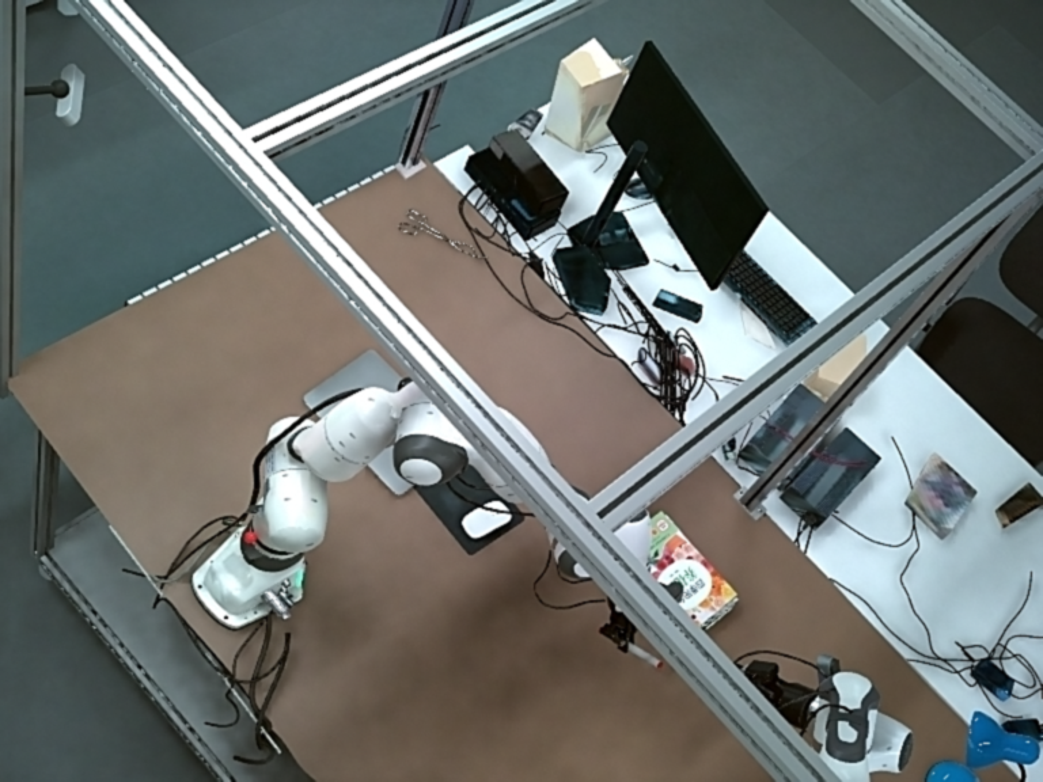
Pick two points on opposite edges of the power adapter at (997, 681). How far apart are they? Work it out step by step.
Real size ≈ 9.1 cm
Opposite edges: (978, 666), (1011, 693)
Size in pixels = sqrt((1011 - 978)^2 + (693 - 666)^2) = 43 px
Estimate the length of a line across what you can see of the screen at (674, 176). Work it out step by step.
Real size ≈ 35.3 cm
Opposite edges: (623, 152), (762, 219)
Size in pixels = sqrt((762 - 623)^2 + (219 - 152)^2) = 154 px
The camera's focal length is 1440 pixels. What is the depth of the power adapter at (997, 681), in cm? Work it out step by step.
Depth = focal length * real size / size in pixels = 1440 * 9.1 / 43 = 304.7 cm
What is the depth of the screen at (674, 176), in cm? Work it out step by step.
Depth = focal length * real size / size in pixels = 1440 * 35.3 / 154 = 330.1 cm
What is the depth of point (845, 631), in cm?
316.8
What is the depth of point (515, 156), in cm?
351.4
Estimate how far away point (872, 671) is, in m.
3.134
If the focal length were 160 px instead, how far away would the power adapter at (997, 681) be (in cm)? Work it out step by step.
Depth = focal length * real size / size in pixels = 160 * 9.1 / 43 = 33.9 cm
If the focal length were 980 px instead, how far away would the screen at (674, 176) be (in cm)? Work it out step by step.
Depth = focal length * real size / size in pixels = 980 * 35.3 / 154 = 224.6 cm
